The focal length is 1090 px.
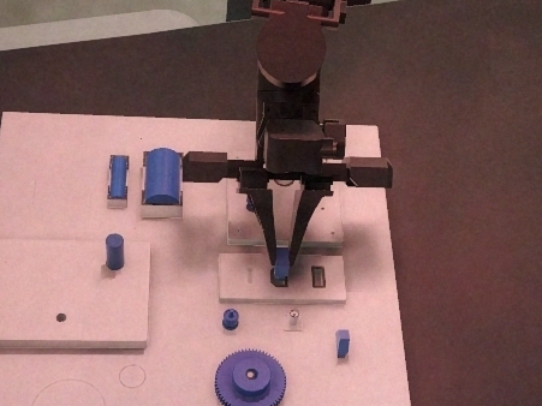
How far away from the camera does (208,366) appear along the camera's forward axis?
3.151 feet

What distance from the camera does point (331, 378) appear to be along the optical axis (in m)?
0.963

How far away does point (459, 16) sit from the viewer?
1278 millimetres

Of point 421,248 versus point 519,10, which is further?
point 519,10

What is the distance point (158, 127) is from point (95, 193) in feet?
0.342

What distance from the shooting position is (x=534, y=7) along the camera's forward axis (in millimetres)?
1298

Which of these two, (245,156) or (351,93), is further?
(351,93)

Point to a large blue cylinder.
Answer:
(158, 163)

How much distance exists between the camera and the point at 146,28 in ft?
6.408

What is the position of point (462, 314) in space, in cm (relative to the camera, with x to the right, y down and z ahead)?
(18.1, 10.5, 102.5)

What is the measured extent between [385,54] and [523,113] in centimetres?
16.8

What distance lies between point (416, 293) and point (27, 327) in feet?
1.178

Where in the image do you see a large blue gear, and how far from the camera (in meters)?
(271,381), 0.946 meters

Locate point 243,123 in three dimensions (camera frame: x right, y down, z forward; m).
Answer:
(-0.028, -0.083, 1.136)

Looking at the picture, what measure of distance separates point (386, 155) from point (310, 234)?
146 millimetres

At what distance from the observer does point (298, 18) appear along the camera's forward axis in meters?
0.889

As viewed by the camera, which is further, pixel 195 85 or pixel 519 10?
pixel 519 10

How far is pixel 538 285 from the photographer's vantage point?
3.453 feet

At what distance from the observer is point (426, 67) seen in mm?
1220
